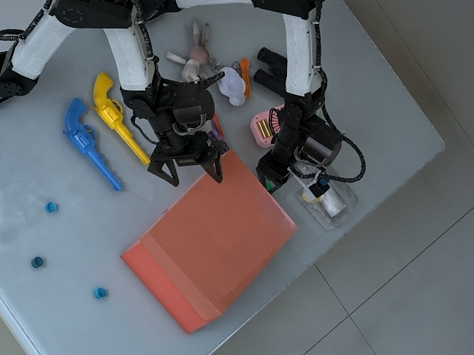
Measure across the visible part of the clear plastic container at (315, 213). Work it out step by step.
Real size ≈ 11.4 cm
Opposite edges: (297, 189), (330, 229)
Apparent size = sqrt((330 - 297)^2 + (229 - 189)^2) = 52 px
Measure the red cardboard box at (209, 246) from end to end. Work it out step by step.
Real size ≈ 32.3 cm
Opposite edges: (156, 299), (266, 190)
Apparent size = sqrt((266 - 156)^2 + (299 - 190)^2) = 155 px
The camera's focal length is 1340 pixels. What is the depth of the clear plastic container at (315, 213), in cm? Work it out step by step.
Depth = focal length * real size / apparent size = 1340 * 11.4 / 52 = 293.8 cm
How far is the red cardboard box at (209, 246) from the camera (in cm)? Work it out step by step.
Depth = focal length * real size / apparent size = 1340 * 32.3 / 155 = 279.2 cm
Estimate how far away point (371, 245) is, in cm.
358.4
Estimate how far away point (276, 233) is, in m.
2.672
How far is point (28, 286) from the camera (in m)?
2.434
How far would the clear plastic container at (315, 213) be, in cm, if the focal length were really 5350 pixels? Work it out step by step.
Depth = focal length * real size / apparent size = 5350 * 11.4 / 52 = 1172.9 cm
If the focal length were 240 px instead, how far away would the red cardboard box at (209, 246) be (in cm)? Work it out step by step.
Depth = focal length * real size / apparent size = 240 * 32.3 / 155 = 50.0 cm
